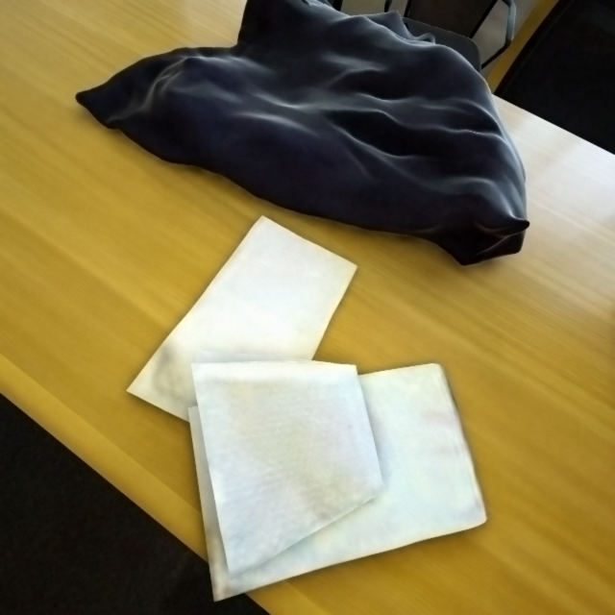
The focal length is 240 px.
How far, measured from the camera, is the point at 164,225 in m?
0.24

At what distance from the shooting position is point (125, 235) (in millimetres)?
231

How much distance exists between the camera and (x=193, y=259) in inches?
9.10

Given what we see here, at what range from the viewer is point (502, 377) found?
0.751 feet

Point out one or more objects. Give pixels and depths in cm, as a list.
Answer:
- white folded paper [264, 474]: 14.3 cm
- dark blue cloth [350, 155]: 24.9 cm

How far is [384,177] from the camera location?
24.6 cm

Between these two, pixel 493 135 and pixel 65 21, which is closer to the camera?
pixel 493 135

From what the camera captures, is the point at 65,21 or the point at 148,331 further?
the point at 65,21

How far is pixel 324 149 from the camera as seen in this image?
244mm

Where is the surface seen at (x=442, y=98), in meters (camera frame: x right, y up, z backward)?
(0.155, 0.240, -0.272)

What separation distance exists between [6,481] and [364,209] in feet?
3.94

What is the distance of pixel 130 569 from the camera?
2.157 ft

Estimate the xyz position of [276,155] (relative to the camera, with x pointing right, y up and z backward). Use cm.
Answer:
(-3.1, 15.0, -23.4)

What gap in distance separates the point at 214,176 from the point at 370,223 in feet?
0.61

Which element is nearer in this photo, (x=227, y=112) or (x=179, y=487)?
(x=179, y=487)

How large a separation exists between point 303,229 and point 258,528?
251 mm

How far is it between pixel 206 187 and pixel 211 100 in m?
0.09

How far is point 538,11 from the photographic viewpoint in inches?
38.29
